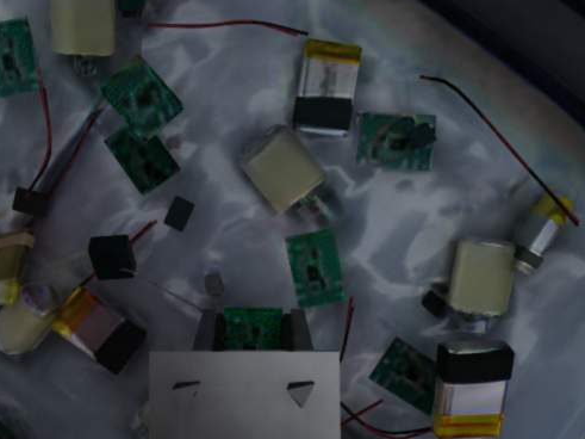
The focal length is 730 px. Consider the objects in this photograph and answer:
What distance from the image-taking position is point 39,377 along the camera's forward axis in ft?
0.869

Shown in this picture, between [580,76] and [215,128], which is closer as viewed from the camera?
[580,76]

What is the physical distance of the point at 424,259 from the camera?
255mm

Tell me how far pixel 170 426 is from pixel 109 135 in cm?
17.2

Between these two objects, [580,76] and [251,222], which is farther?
[251,222]

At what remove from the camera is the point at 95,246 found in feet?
0.670

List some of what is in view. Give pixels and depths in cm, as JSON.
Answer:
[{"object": "electronic component", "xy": [468, 378], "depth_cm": 21.2}]

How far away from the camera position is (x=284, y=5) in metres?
0.247

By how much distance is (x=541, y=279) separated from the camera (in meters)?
0.255

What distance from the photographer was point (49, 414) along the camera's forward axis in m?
0.265

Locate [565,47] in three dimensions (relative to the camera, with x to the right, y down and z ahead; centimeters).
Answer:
(7.4, -4.7, 20.1)

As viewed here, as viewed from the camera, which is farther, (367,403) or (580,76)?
(367,403)

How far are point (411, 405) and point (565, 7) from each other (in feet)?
0.479

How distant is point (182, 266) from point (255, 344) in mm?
57

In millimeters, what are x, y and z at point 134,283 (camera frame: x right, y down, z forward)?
(-57, 23, 260)

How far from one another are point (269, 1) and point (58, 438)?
6.90 inches

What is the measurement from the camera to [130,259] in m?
0.208

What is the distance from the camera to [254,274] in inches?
10.17
